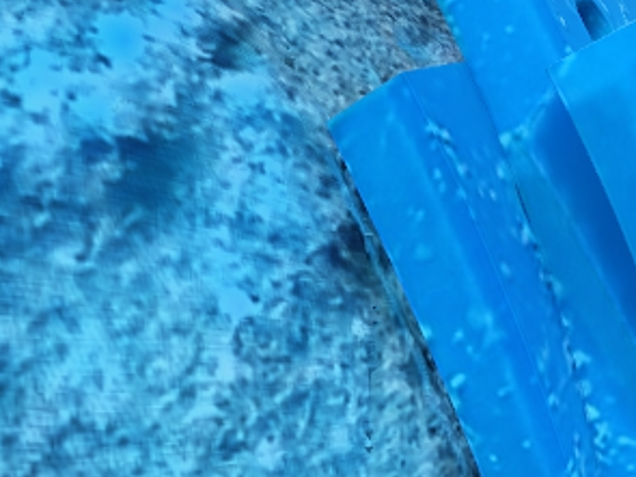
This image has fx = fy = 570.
Prompt: In this picture, how far from the camera is point column 139, row 257? Write numbers in words.
Response: one hundred thirty-seven millimetres

Prompt: From where this photo was taken, how far away is point column 285, row 273? Write numbers in words.
Response: one hundred seventy millimetres

Prompt: Distance of point column 285, row 273 relative to point column 628, row 348? Write numbers in words.
Response: one hundred eleven millimetres

